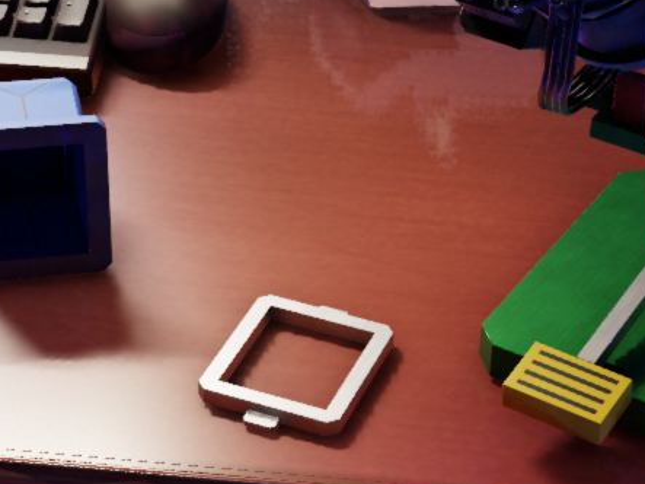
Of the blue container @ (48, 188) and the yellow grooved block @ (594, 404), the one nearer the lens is the yellow grooved block.
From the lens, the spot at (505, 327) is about 911 mm away.
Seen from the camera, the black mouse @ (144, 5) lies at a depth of 1089 mm.
